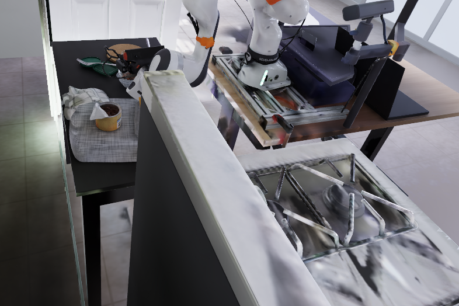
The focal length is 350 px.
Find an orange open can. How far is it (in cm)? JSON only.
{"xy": [112, 121], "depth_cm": 114.8}
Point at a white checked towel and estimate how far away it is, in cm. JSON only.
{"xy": [79, 99], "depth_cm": 117.4}
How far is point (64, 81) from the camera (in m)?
1.37
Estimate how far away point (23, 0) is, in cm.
260.6
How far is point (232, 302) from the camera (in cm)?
38.0
